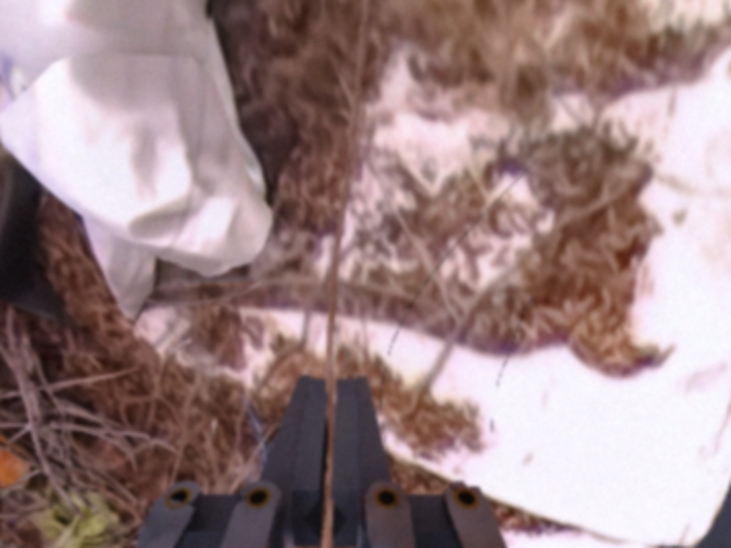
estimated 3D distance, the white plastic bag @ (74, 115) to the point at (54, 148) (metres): 0.014
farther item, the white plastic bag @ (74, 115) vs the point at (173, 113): point at (173, 113)
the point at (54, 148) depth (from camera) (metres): 0.137
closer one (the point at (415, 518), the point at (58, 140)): point at (415, 518)
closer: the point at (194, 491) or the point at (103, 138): point at (194, 491)
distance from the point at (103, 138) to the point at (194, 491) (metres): 0.133
